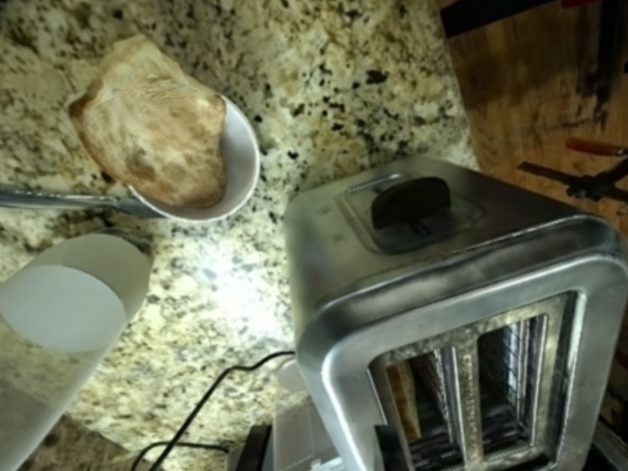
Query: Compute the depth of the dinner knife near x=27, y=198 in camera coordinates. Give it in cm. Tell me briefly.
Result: The dinner knife near x=27, y=198 sits 26.1cm from the camera.
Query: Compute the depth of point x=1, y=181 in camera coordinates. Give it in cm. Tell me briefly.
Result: Point x=1, y=181 sits 26.0cm from the camera.
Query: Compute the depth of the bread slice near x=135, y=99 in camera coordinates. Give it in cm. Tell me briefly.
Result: The bread slice near x=135, y=99 sits 18.0cm from the camera.
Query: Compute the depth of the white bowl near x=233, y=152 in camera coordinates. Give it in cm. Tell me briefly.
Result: The white bowl near x=233, y=152 sits 26.7cm from the camera.
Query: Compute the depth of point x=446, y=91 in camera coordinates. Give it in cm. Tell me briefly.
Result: Point x=446, y=91 sits 27.4cm from the camera.
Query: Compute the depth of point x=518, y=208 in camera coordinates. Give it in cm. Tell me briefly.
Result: Point x=518, y=208 sits 14.9cm from the camera.
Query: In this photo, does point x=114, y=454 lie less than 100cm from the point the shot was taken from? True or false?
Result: true
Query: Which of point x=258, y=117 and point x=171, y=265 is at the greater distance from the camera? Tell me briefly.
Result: Of point x=258, y=117 and point x=171, y=265, the one sitting further away is point x=171, y=265.
